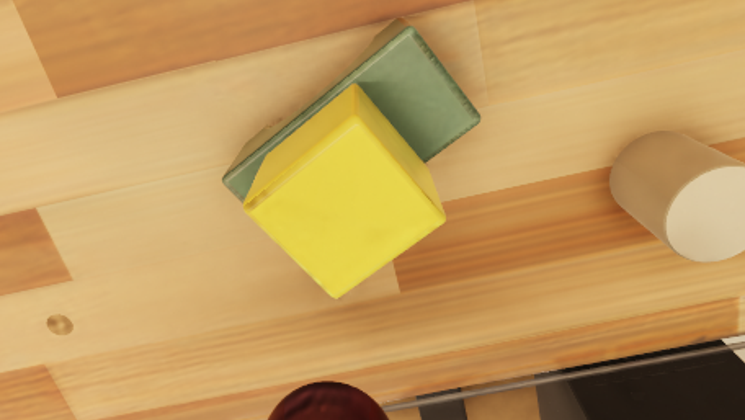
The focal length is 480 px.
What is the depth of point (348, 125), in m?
0.087
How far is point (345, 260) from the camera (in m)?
0.096
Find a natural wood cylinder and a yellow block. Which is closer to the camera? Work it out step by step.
Natural wood cylinder: at (695, 192), depth: about 12.3 cm
Yellow block: at (322, 183), depth: about 9.0 cm
Depths: 9.0 < 12.3
Closer to the camera: yellow block
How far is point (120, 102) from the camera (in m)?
0.144
